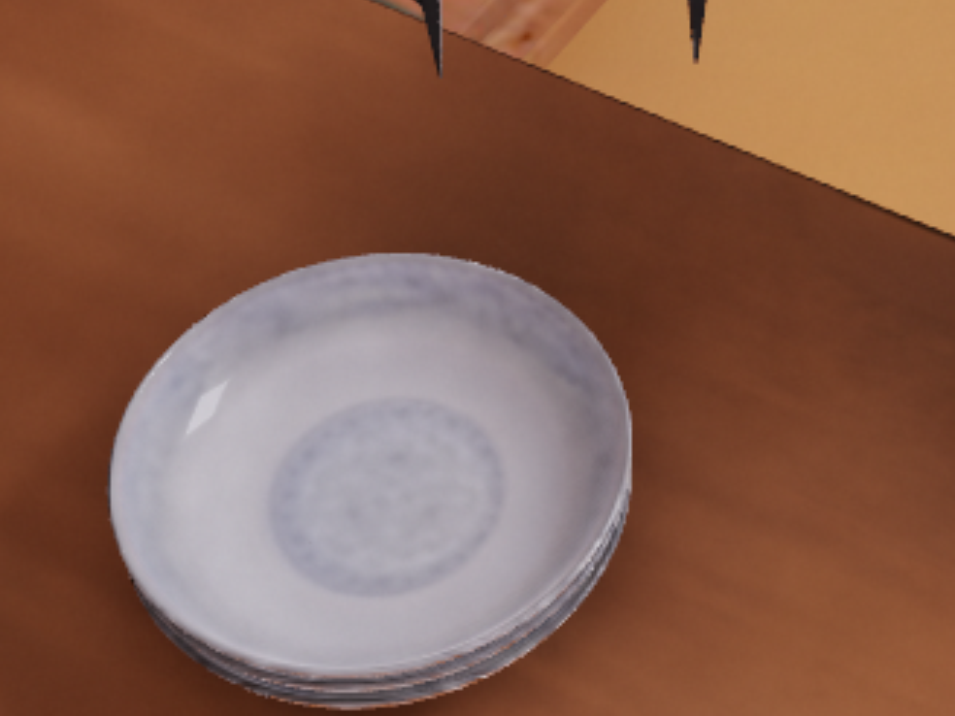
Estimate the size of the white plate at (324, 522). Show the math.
True size ≈ 20.5 cm
Opposite edges: (108, 465), (631, 465)
Apparent size = 631 - 108 = 523 px
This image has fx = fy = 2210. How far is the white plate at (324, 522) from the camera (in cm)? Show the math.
Depth = focal length × true size / apparent size = 2210 × 20.5 / 523 = 86.6 cm
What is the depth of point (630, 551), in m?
0.92
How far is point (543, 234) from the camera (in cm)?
103.9
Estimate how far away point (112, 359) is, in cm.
97.8
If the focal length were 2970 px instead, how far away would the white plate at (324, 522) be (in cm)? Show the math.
Depth = focal length × true size / apparent size = 2970 × 20.5 / 523 = 116.4 cm
